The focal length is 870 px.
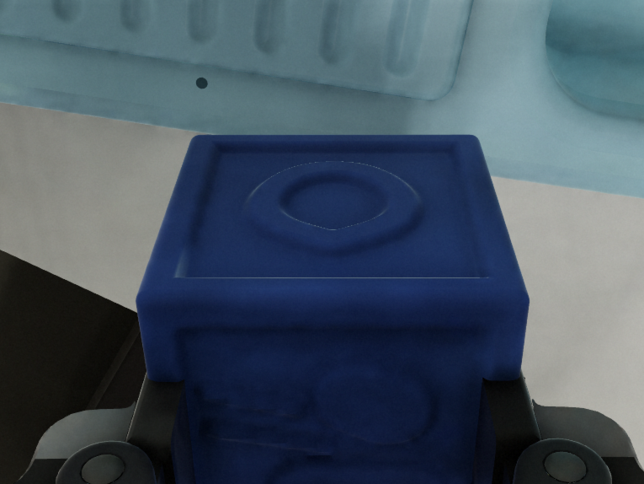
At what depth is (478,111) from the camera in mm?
220

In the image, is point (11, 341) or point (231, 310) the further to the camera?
point (11, 341)

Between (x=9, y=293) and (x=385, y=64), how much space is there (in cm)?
105.4

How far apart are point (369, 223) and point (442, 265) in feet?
0.046

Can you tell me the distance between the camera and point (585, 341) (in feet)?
1.239

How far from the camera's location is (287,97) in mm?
219

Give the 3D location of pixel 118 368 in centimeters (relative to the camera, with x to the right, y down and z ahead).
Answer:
(-23.0, 14.2, 98.6)

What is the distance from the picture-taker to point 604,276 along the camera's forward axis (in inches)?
14.19

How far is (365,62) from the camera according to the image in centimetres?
21.1

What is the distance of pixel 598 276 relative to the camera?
360 millimetres

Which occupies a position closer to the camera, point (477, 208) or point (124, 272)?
point (477, 208)

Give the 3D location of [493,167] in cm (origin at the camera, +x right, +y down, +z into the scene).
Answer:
(4.5, -2.0, 22.8)

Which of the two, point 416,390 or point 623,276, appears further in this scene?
point 623,276

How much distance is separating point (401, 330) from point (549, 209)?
239 millimetres

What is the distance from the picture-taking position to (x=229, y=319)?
11.9 centimetres

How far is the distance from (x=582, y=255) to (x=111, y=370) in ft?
2.596

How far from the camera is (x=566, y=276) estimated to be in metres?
0.361
